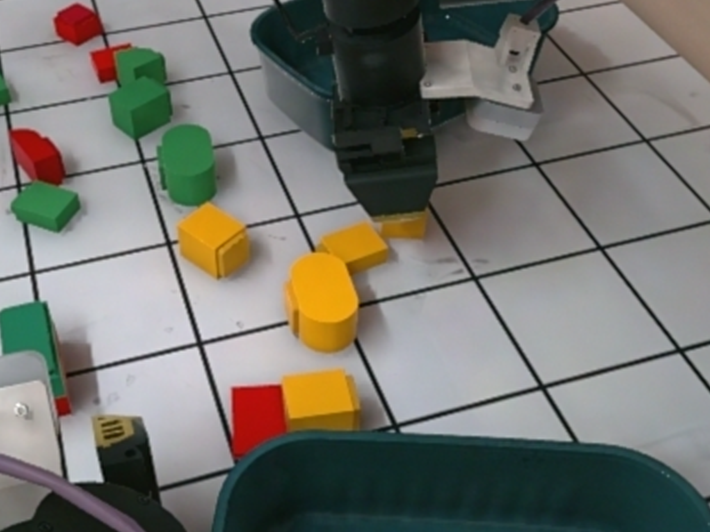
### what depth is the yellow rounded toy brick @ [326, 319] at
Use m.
0.574 m

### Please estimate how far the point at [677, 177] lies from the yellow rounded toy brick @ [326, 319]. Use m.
0.333 m

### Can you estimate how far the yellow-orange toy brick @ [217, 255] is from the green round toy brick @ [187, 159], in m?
0.100 m

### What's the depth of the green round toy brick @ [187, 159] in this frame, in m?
0.678 m

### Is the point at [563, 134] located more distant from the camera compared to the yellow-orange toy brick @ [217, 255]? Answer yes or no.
yes

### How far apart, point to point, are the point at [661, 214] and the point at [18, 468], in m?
0.558 m

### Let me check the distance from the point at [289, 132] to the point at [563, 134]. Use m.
0.228 m

